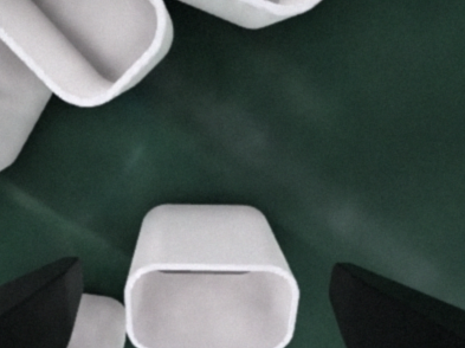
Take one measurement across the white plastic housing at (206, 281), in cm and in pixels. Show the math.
Physical size ≈ 4.0 cm
Endpoints: (126, 281), (295, 281)
Size in pixels = 295 - 126 = 169 px
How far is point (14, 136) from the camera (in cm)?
10.9
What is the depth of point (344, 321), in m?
0.099
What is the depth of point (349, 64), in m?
0.116
